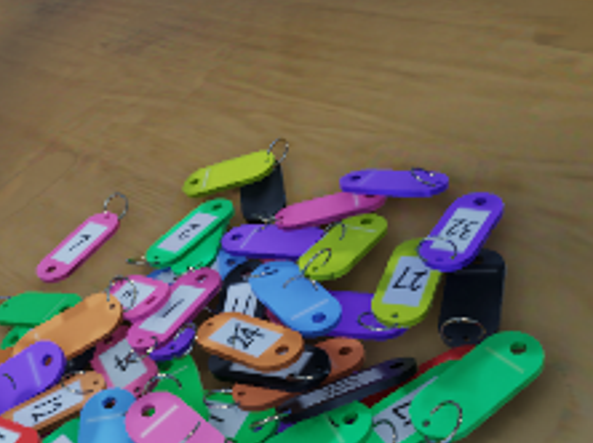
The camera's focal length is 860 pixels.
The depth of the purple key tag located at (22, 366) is 34.0 centimetres.
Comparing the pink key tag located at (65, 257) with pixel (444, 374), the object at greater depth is the pink key tag located at (65, 257).
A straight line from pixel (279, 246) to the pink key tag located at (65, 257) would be 11.2 centimetres long.
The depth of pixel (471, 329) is 30.1 centimetres.
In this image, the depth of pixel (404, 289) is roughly 32.2 centimetres.
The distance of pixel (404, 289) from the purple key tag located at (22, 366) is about 15.3 centimetres.
